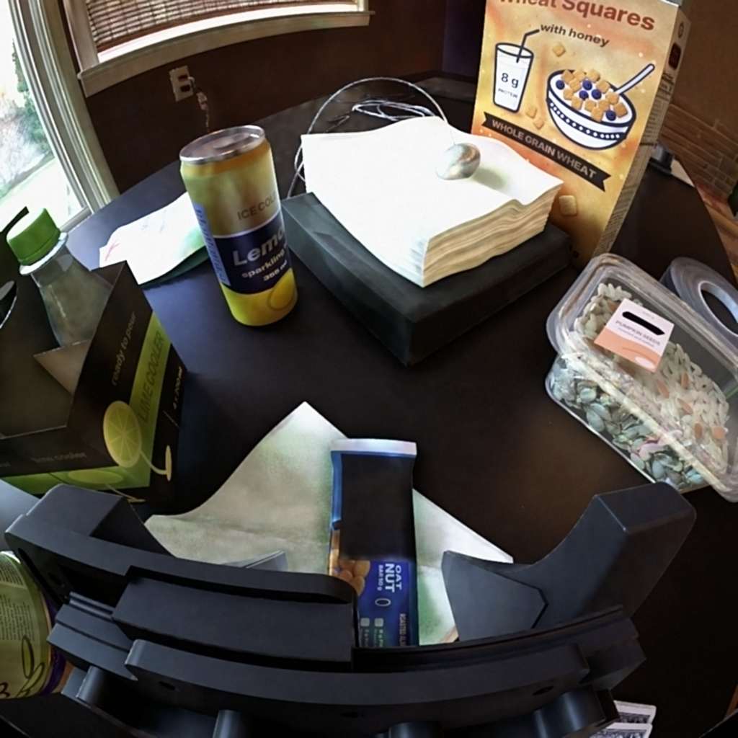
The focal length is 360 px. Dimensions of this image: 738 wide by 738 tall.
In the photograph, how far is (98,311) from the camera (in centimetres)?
15.1

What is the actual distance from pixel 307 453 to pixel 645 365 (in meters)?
0.218

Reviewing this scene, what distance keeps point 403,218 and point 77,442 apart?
22.7 cm

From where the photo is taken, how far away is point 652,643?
0.133 m

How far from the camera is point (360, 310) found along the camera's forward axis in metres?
0.272

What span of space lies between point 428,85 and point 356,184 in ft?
2.666

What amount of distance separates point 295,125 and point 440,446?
647mm

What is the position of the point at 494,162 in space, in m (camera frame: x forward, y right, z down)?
(0.272, 0.112, -0.184)

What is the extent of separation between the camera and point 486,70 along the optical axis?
277 millimetres

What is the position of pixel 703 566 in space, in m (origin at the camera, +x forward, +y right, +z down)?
(0.155, 0.247, 0.147)

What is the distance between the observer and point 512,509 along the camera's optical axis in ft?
0.646

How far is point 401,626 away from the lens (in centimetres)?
13.4

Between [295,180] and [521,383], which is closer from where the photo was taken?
[521,383]

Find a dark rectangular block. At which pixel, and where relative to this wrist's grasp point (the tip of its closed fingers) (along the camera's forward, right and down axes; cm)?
(437, 308), offset (9.6, 4.9, -12.7)

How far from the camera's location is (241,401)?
0.240 meters

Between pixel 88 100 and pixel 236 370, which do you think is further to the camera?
pixel 88 100

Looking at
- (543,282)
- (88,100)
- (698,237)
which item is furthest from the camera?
(88,100)

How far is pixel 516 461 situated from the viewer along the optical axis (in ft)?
0.704
